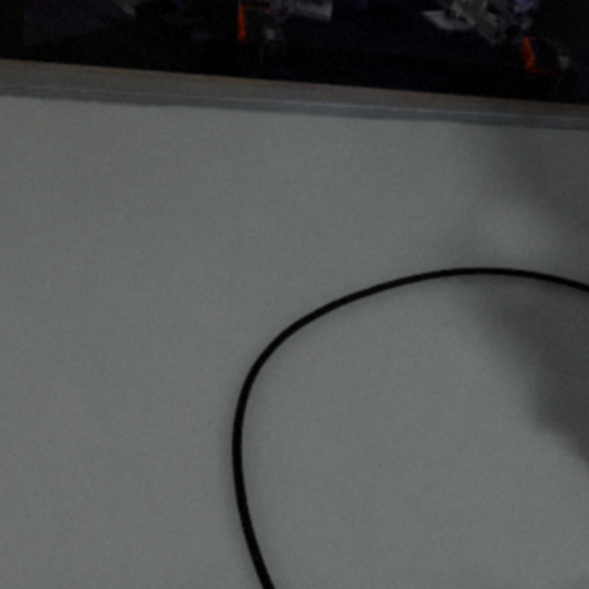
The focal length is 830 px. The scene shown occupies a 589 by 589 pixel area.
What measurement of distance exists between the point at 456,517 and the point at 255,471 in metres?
0.082

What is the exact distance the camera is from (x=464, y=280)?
0.439 meters

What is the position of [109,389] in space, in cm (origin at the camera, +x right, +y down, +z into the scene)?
(-7.6, 3.9, 33.9)

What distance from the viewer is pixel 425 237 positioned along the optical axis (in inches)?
18.06

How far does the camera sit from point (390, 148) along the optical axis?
1.694 feet

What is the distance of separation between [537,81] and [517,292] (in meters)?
0.341

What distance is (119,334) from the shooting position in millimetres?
361

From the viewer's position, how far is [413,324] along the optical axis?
0.406 meters

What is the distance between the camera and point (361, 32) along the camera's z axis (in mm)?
685

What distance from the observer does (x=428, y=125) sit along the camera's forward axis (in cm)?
54.6

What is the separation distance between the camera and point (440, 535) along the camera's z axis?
0.323 m

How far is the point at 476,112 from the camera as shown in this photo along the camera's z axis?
0.570 meters

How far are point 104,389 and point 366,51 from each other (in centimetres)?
42.0

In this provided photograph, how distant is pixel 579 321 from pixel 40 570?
29.3cm

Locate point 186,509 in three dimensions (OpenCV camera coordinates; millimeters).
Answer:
(-40, 79, 307)

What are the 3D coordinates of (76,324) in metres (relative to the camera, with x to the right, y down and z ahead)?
(-0.096, 0.013, 0.359)

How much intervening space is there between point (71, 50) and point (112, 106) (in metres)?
0.138
